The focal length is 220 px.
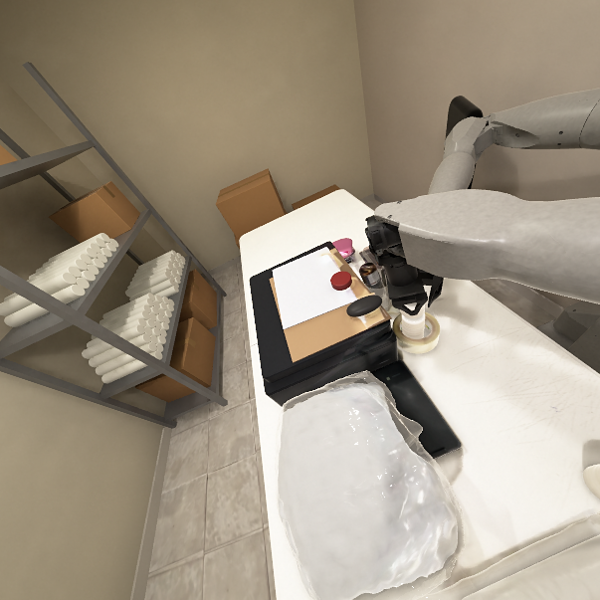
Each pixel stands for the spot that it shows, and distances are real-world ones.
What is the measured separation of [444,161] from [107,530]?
2.008 meters

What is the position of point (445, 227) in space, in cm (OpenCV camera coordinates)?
(18.8, -9.2, 28.3)

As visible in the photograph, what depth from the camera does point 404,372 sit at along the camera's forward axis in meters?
0.542

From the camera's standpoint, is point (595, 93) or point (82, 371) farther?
point (82, 371)

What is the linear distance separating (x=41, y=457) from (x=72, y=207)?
1259 millimetres

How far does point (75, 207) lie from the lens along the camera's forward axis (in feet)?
4.275

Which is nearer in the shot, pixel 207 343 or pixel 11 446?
pixel 11 446

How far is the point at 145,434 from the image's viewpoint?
1363 mm

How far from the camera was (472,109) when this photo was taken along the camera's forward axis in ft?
2.857

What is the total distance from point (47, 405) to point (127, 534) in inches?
28.72

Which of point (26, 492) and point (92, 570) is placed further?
point (92, 570)

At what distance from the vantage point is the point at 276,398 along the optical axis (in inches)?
21.88

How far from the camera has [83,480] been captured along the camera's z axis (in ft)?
3.280

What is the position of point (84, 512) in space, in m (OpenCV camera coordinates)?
(-0.928, 0.924, 0.955)

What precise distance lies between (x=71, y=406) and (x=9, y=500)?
1.173 feet

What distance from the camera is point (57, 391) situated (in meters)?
1.056

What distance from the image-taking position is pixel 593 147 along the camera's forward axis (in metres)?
0.515

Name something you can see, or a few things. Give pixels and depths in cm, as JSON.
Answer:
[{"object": "large black box", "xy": [351, 353], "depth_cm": 52.2}, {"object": "bottle", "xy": [369, 277], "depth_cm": 60.6}, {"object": "brown envelope", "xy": [299, 336], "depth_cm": 55.7}]
